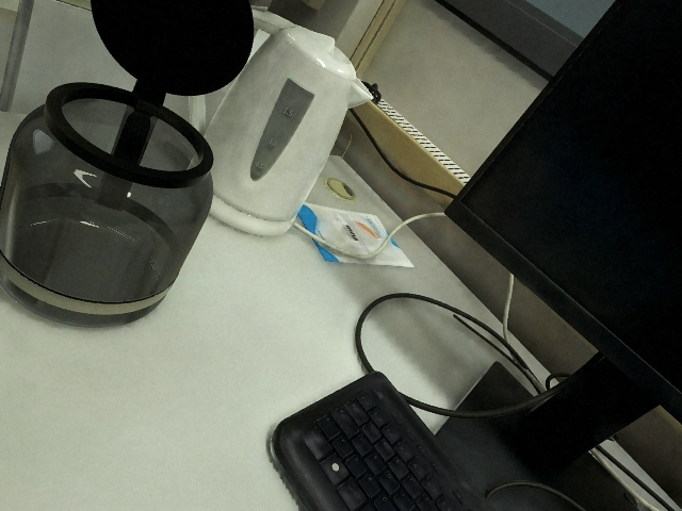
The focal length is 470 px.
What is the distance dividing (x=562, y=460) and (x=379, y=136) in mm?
615

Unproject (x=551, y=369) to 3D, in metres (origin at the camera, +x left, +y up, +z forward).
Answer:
(-0.365, -0.199, 0.811)

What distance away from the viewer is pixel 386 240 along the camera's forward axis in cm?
79.2

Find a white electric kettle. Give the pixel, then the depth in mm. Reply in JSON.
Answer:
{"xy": [307, 91], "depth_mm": 514}

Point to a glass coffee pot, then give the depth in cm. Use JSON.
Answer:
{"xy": [64, 196], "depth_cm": 30.2}

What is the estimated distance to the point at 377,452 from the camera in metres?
0.420

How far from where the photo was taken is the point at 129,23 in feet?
1.161

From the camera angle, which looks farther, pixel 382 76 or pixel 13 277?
pixel 382 76

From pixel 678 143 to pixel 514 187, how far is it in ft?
0.438

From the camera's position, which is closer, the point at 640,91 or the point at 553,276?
the point at 640,91

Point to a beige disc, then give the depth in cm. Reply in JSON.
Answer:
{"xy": [331, 182], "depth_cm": 86.8}

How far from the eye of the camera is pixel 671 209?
394 mm

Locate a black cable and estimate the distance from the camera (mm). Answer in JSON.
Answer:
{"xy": [470, 415], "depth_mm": 482}

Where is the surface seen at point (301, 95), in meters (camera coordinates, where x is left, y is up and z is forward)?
(0.044, 0.177, 0.515)

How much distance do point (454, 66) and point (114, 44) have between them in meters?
0.661

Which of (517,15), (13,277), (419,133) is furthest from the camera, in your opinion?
(419,133)

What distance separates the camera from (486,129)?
841 mm

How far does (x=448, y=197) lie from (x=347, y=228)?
20.2cm

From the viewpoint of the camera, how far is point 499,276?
85.2 cm

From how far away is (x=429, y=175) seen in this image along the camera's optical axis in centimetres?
84.6

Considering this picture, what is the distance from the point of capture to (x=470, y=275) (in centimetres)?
88.5
